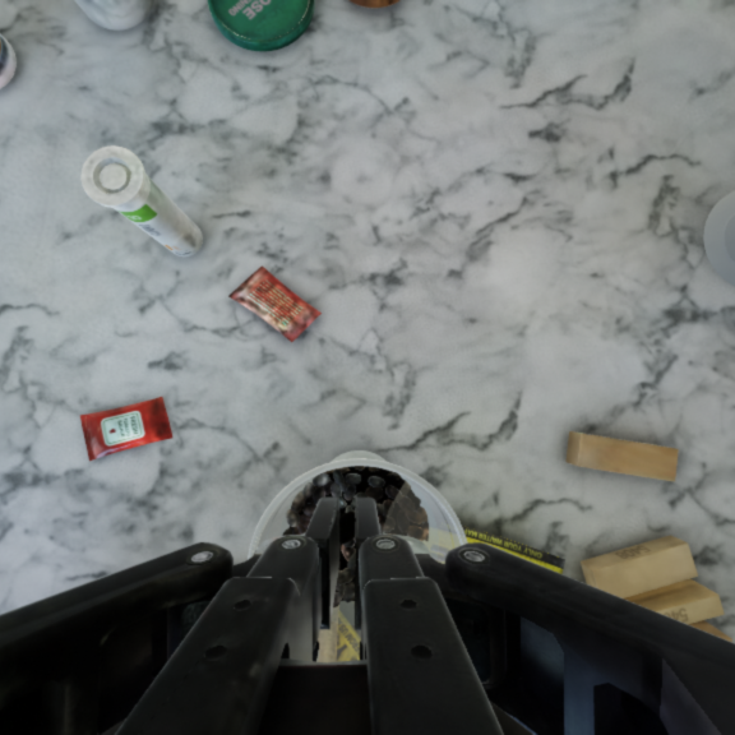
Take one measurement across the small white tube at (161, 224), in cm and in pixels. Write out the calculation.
Actual size ≈ 2.7 cm
Opposite edges: (152, 236), (177, 206)
Size in pixels = sqrt((177 - 152)^2 + (236 - 206)^2) = 39 px
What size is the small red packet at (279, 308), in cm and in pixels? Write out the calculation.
Actual size ≈ 6.2 cm
Opposite edges: (244, 280), (305, 329)
Size in pixels = sqrt((305 - 244)^2 + (329 - 280)^2) = 78 px
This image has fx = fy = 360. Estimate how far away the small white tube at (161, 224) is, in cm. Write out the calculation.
Distance = focal length * actual size / size in pixels = 360 * 2.7 / 39 = 24.9 cm
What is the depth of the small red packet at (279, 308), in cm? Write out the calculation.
Distance = focal length * actual size / size in pixels = 360 * 6.2 / 78 = 28.6 cm
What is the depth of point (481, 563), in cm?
7.2
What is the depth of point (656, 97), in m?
0.299
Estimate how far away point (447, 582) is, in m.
0.074
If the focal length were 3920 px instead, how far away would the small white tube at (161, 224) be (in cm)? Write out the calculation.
Distance = focal length * actual size / size in pixels = 3920 * 2.7 / 39 = 271.4 cm
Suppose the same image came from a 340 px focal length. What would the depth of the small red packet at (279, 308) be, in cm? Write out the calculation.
Distance = focal length * actual size / size in pixels = 340 * 6.2 / 78 = 27.0 cm
